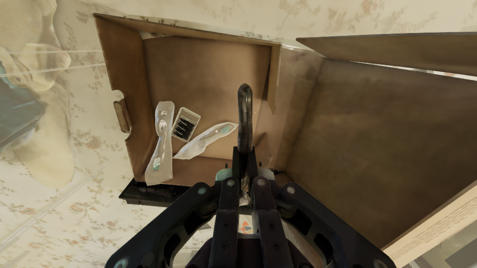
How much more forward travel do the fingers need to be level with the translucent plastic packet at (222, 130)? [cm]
approx. 17.8 centimetres

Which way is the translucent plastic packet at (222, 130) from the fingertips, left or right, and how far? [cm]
4.0 centimetres left

